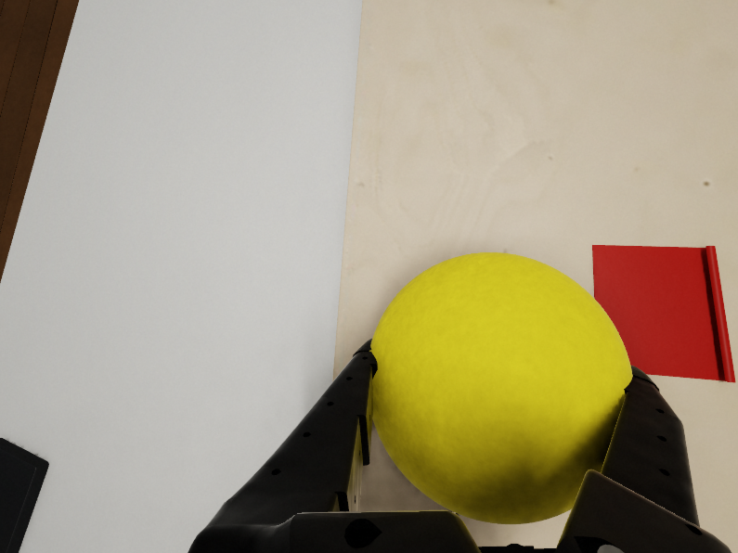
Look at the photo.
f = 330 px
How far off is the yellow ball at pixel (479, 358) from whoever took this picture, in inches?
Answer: Approx. 3.2 in
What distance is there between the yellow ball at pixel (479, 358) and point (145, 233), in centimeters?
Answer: Approx. 18.5 cm
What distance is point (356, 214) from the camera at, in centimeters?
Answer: Approx. 15.1 cm
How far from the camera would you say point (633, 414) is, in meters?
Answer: Approx. 0.074 m
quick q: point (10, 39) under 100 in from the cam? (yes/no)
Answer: Yes
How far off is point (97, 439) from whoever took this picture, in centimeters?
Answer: Approx. 17.5 cm
